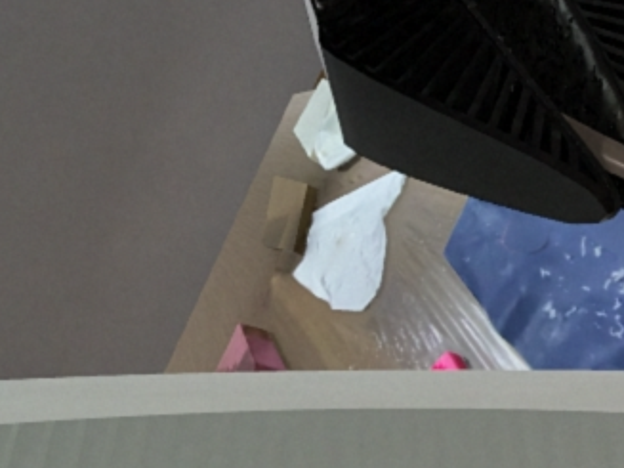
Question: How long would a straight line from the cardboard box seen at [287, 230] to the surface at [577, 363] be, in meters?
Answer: Approx. 0.499 meters.

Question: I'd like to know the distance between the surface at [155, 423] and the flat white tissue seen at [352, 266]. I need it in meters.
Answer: Approx. 0.449 meters.

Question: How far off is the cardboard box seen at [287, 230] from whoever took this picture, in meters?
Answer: Approx. 0.699 meters.

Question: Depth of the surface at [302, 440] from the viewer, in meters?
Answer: Approx. 0.086 meters.

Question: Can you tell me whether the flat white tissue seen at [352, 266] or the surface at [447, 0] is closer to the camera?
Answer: The surface at [447, 0].

